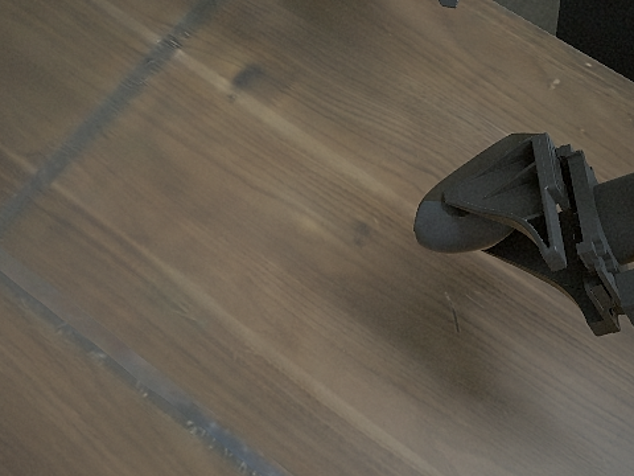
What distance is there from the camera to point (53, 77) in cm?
121.5

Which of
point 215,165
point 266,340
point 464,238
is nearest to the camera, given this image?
point 464,238

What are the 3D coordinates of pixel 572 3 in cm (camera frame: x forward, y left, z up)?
(138.9, -27.4, 25.1)

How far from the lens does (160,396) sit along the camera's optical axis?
1.067 meters

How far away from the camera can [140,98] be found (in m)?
1.196

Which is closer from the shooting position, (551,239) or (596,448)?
(551,239)

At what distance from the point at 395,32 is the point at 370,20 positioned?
27mm

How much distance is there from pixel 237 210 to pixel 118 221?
0.350ft

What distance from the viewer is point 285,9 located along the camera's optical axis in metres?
1.224

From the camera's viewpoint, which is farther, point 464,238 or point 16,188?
point 16,188

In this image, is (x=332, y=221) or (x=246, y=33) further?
(x=246, y=33)

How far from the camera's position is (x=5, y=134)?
3.913ft

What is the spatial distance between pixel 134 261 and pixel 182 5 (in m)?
0.270

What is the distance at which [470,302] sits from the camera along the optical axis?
107.8 cm

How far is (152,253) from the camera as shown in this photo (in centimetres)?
112.5

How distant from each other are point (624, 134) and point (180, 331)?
422 millimetres

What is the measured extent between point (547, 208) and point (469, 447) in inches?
10.46

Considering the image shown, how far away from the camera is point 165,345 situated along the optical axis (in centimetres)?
108.6

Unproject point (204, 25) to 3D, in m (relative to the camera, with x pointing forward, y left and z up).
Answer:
(1.225, 0.107, 0.202)

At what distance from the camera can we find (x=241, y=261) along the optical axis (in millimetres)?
1114

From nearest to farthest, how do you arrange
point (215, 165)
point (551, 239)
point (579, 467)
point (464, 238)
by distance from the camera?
point (551, 239) → point (464, 238) → point (579, 467) → point (215, 165)

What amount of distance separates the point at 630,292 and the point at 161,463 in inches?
17.06

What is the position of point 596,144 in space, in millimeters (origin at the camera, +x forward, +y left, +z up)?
(1131, -244, 81)
